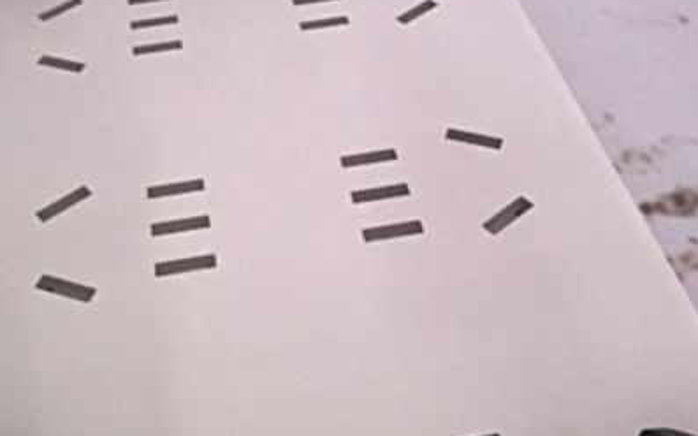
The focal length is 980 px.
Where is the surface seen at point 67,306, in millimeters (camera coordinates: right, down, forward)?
(-32, 10, 111)

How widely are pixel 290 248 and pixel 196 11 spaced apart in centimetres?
5.0

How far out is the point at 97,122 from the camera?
0.13 metres

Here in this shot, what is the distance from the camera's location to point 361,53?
0.463ft

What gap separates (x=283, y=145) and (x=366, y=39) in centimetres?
2.5

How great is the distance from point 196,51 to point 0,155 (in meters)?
0.03

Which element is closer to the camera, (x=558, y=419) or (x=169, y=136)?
(x=558, y=419)

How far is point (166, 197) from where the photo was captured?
12.2 centimetres

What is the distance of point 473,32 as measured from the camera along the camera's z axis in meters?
0.14

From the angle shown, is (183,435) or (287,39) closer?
(183,435)

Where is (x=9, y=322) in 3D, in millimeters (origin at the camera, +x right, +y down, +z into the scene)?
(-39, 12, 110)

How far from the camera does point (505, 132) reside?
0.427ft

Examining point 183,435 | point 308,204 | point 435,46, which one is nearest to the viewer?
point 183,435

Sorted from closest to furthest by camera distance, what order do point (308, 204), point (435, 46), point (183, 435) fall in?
point (183, 435)
point (308, 204)
point (435, 46)

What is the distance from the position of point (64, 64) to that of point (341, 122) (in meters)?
0.04

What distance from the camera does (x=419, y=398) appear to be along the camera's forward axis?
0.340ft

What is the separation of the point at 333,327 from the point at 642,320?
0.03 m

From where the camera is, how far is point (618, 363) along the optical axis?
0.11 metres

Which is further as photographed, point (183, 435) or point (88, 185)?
point (88, 185)

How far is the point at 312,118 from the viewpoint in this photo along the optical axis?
13.2cm

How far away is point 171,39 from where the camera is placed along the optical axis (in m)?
0.14

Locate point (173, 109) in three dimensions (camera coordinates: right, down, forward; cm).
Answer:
(-2.4, -1.5, 13.3)

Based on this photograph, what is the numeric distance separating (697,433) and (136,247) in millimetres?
65
